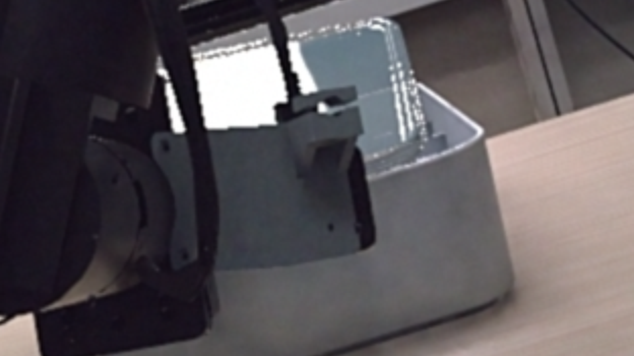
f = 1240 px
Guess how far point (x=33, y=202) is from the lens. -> 0.355 meters
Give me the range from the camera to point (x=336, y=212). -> 0.460 meters
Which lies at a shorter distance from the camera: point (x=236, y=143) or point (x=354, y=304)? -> point (x=236, y=143)
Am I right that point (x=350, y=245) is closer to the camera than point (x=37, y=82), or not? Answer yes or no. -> no
